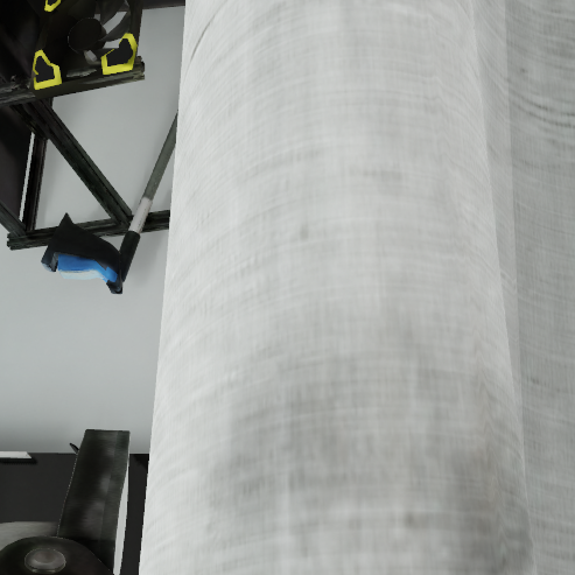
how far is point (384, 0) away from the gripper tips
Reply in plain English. The Euclidean distance from the gripper fingertips to point (384, 0) is 9.3 cm.
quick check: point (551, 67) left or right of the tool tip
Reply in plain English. Point (551, 67) lies to the gripper's right.
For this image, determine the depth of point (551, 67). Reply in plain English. Point (551, 67) appears at a camera distance of 29.6 cm.
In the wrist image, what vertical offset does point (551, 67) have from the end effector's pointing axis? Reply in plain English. In gripper coordinates, the vertical delta from the gripper's pointing axis to point (551, 67) is 5.5 cm up.
